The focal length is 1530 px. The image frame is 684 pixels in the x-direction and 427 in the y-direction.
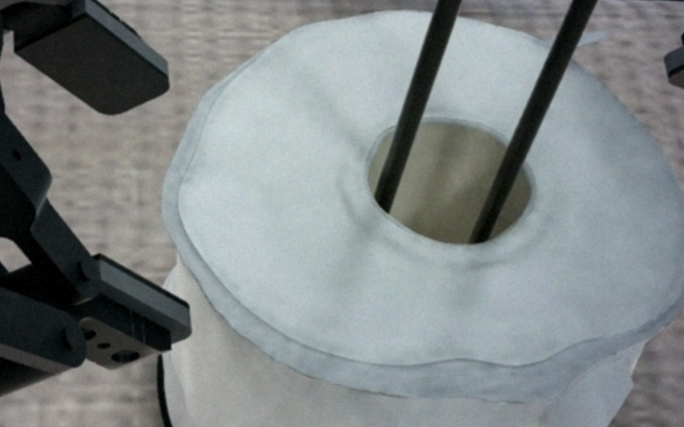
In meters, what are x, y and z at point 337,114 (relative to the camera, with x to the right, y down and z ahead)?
(-0.001, -0.025, 0.385)

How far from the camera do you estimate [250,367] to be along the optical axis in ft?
1.209

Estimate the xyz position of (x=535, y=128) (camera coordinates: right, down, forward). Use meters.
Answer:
(0.045, -0.020, 0.360)

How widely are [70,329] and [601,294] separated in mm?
128

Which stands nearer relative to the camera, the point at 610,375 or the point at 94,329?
the point at 94,329

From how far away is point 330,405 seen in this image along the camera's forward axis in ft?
1.164

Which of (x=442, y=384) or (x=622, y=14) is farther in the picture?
(x=622, y=14)

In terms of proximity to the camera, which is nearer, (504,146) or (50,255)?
(50,255)

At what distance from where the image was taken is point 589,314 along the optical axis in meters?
0.359

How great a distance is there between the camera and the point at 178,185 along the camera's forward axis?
36.9 centimetres

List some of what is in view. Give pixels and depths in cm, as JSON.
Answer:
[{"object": "black paper towel holder", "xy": [536, 104], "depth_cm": 35.3}]

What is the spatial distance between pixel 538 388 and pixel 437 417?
24 millimetres

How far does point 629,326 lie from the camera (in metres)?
0.359

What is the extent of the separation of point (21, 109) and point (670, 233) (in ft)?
0.743

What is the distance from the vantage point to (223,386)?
38.4 cm

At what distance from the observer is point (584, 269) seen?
14.39 inches

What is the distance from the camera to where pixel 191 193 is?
14.42 inches

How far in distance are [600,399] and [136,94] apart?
0.457 ft
